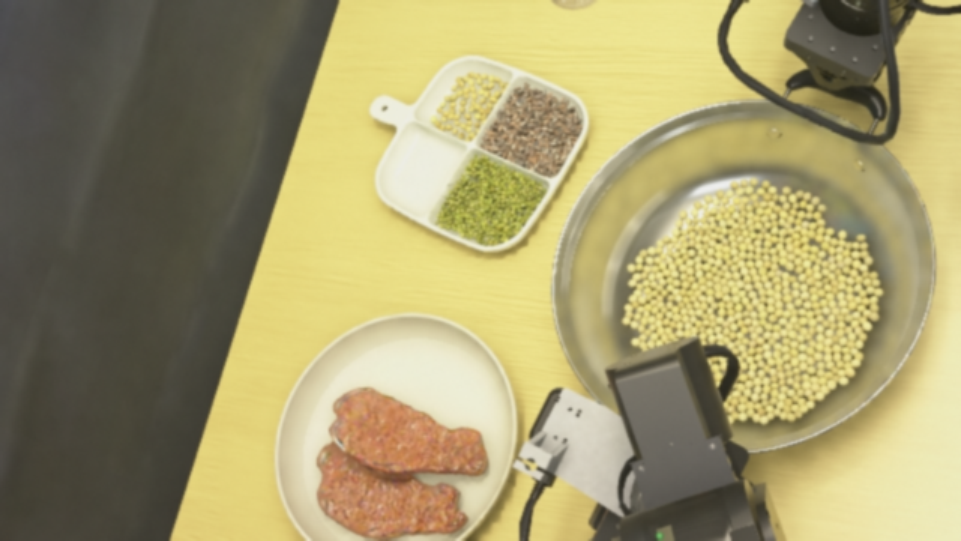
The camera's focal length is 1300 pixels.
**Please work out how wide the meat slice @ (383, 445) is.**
5.7 centimetres.

